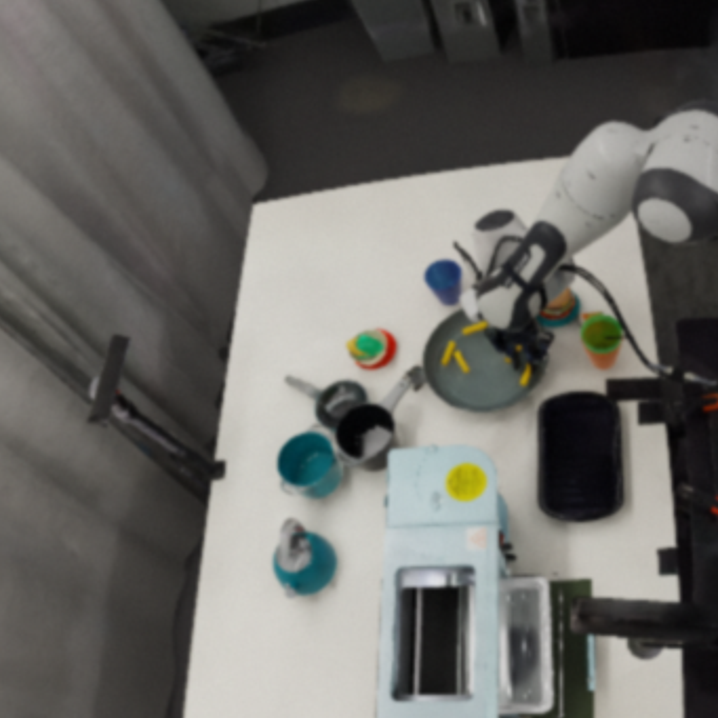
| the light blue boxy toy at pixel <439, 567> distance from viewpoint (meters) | 1.23 |
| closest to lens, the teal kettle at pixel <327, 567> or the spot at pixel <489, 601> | spot at pixel <489, 601> |
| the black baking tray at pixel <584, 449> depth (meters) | 1.46 |
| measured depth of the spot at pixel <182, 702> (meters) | 2.19 |
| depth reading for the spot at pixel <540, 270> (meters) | 1.16 |
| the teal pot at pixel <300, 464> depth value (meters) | 1.62 |
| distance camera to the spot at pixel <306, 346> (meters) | 1.77 |
